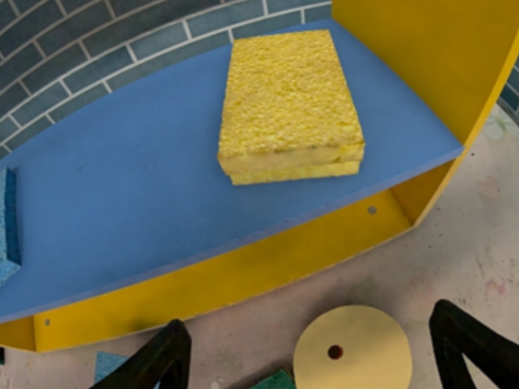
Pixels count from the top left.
Do I correct left or right to get aligned with the pale yellow disc at (362, 359)? Reply in plain English.
Right!

The yellow cleaning sponge at (295, 72) closer than 200 mm to the fingertips? (yes/no)
yes

Exercise: find the lateral displacement from the fingertips to pixel (370, 281). I need it in mm. Reply in plain English.
For pixel (370, 281): 76 mm to the right.

Give the fingertip-relative position of pixel (280, 356), gripper frame. I need it in mm. Reply in plain English.
Move the gripper 13 mm to the left, 161 mm down and 86 mm forward.

